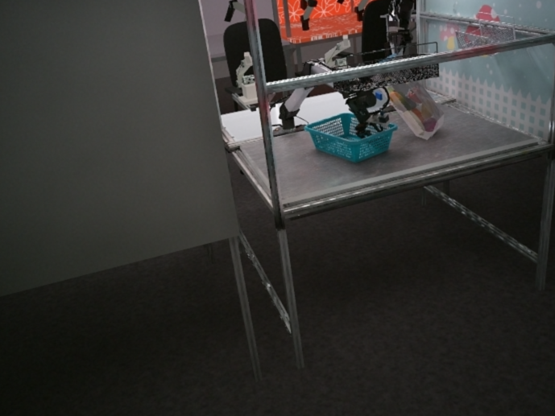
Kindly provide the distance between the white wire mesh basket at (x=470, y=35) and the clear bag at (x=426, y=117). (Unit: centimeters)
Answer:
41 cm.
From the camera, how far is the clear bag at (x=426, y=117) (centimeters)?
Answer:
234 cm.
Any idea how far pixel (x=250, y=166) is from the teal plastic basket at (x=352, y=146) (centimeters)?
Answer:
48 cm.
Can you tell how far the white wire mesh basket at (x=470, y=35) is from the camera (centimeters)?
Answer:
234 cm.
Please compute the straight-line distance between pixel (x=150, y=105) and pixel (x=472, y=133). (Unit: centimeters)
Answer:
143 cm.
